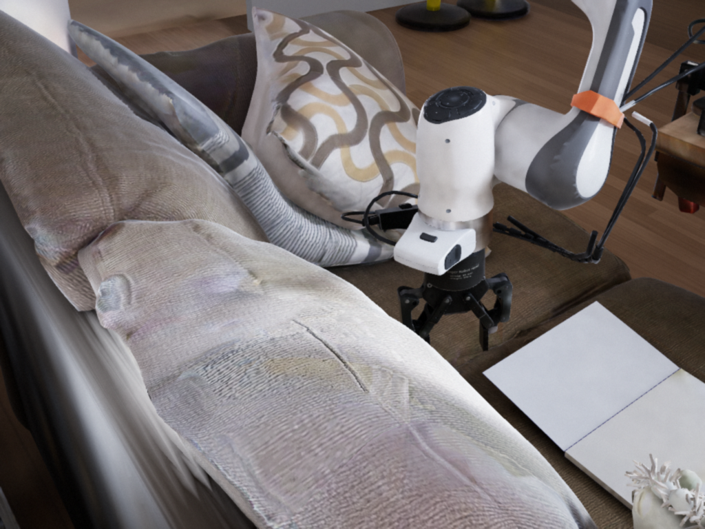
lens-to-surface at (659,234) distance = 242 cm
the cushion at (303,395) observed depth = 63 cm
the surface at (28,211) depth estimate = 86 cm
